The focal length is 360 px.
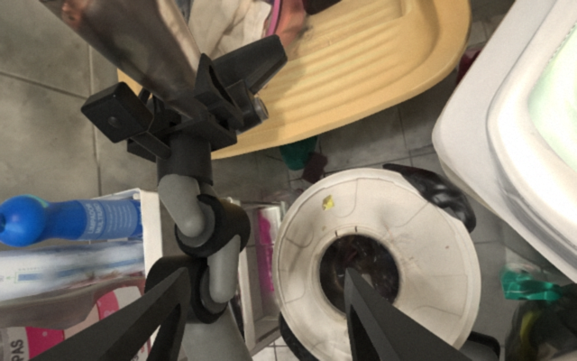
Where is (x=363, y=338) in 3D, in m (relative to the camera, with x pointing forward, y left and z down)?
(0.135, -0.028, 0.059)

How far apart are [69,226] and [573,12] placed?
1.989 feet

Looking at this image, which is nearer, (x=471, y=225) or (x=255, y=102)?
(x=255, y=102)

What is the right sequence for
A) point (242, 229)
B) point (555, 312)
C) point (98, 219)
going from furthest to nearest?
point (555, 312), point (98, 219), point (242, 229)

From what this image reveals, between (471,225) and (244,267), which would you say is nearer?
(471,225)

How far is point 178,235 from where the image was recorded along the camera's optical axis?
0.33 m

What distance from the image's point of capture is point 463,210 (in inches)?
28.38

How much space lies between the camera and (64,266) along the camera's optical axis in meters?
0.46

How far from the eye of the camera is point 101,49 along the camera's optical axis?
0.34 m

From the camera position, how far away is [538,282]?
0.86 meters

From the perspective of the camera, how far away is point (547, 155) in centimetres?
33.0

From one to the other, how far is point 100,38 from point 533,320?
100.4 centimetres

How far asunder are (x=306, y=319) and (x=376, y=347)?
2.433 feet

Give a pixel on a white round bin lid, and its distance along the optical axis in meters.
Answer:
(365, 209), 0.759 meters

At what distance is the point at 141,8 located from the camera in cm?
32.4

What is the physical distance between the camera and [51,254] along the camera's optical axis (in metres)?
0.45

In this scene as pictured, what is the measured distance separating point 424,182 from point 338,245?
0.29m

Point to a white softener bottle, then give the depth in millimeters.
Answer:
(39, 262), 437 millimeters

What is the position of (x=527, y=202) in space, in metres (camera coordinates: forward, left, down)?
(0.346, -0.227, 0.021)

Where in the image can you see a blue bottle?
[82,216]
